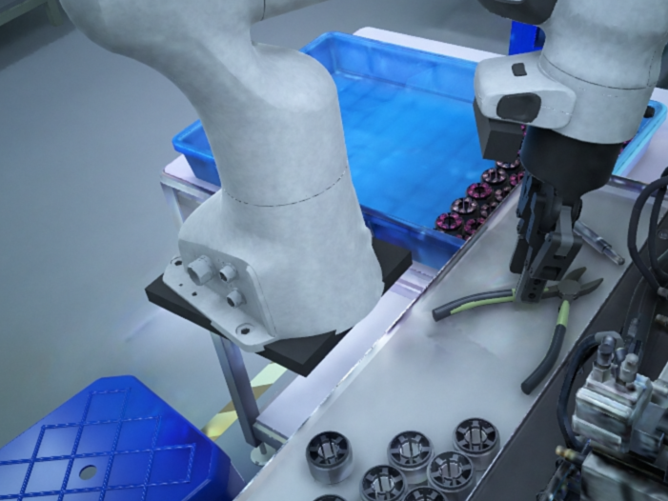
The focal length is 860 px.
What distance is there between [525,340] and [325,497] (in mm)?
232

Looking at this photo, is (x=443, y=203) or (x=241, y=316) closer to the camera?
(x=241, y=316)

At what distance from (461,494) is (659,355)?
0.677ft

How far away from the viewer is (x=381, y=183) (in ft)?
3.80

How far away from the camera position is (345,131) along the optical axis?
127.3 centimetres

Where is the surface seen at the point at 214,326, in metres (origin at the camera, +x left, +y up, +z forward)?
(0.110, -0.070, 0.797)

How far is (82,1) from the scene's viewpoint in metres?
0.56

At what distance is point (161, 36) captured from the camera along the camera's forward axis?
0.58m

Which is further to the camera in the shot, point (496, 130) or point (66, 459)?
point (66, 459)

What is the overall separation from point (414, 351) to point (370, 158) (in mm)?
507

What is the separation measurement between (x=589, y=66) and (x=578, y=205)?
0.12 m

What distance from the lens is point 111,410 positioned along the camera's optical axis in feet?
4.05

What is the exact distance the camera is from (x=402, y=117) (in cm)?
128.1

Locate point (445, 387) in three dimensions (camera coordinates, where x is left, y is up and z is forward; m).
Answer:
(-0.093, -0.114, 0.716)

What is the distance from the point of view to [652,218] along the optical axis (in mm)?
670

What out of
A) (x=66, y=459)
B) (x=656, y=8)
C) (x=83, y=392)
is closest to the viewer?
(x=656, y=8)

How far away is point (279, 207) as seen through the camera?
693 millimetres
